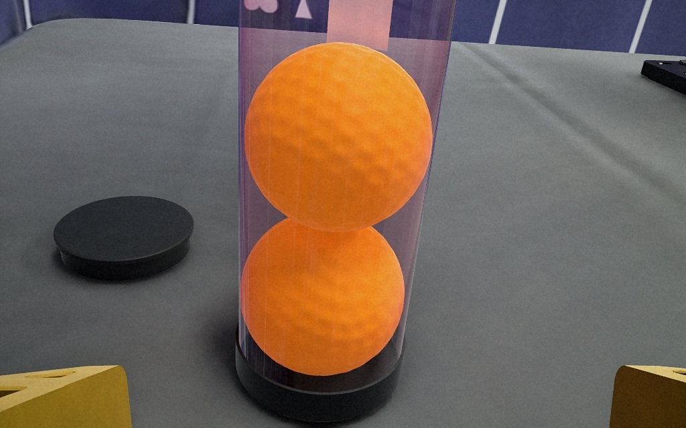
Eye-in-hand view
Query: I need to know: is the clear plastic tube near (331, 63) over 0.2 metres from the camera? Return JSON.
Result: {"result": false}
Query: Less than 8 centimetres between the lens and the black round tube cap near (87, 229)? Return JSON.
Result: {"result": false}
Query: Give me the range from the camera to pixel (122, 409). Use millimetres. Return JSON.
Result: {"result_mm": 93}
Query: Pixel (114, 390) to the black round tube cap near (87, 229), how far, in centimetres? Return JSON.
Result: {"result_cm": 10.6}
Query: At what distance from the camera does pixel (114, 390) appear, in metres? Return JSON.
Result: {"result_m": 0.090}
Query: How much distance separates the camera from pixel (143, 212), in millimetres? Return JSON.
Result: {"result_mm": 196}
